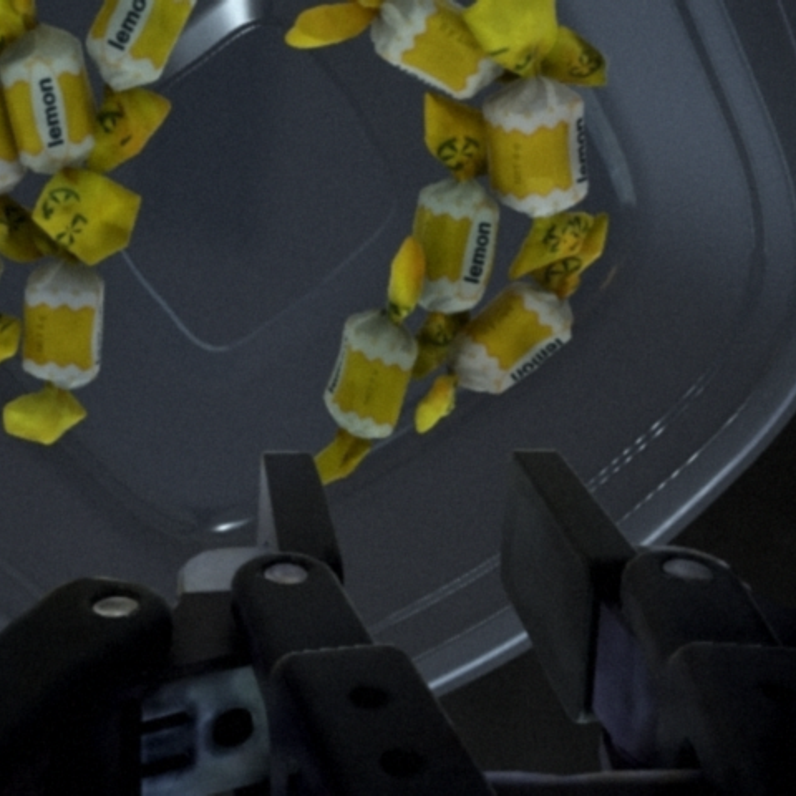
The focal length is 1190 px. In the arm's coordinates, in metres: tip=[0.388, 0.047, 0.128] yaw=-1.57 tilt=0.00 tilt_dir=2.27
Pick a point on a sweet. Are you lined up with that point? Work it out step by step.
Sweet: at (433, 25)
Going straight down, the gripper lands at: (350, 370)
Gap right in the image ≈ 0.012 m
Gap up in the image ≈ 0.065 m
Image right, in the arm's axes = (cos(yaw), sin(yaw)) = (cos(-1.57), sin(-1.57)) = (0.001, -1.000)
Image up, in the arm's axes = (-sin(yaw), cos(yaw)) = (1.000, 0.001)
Move = gap right × image right + gap up × image up = 0.012 × (0.001, -1.000) + 0.065 × (1.000, 0.001) = (0.065, -0.012) m
Goal = tip + move = (0.388, 0.047) + (0.065, -0.012) = (0.453, 0.035) m
Distance to move = √(0.065² + (-0.012)²) = 0.066 m
Lined up (within 0.02 m)? 0.066 ≥ 0.02, so no
